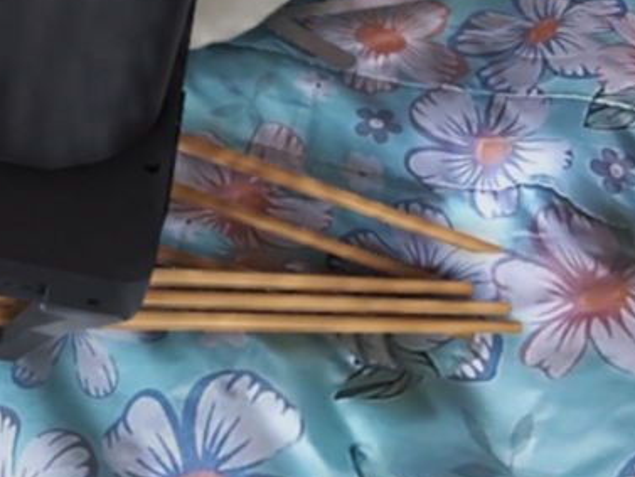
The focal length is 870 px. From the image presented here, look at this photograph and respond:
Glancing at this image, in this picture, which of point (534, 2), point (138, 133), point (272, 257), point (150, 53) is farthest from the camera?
point (534, 2)

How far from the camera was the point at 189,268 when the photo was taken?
0.960ft

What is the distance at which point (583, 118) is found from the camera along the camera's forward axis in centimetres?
33.5

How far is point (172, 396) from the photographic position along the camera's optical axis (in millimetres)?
261

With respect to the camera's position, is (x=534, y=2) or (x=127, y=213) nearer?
(x=127, y=213)

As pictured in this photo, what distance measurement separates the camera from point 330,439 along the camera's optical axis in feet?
0.847

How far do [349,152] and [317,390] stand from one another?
107 millimetres

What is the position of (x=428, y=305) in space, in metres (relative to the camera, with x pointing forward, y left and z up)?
(0.278, -0.036, -0.022)

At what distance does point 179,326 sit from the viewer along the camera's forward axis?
0.274 metres

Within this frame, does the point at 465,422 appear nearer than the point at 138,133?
No

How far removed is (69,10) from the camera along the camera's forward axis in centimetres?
15.1

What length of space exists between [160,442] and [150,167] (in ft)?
0.315

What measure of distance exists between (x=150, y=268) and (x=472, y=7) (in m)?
0.262

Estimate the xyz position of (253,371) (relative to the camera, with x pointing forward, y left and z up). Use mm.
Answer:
(265, 19, -41)

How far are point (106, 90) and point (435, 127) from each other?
0.646 ft

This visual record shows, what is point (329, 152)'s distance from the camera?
33.7cm

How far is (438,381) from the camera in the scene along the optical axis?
0.273 m
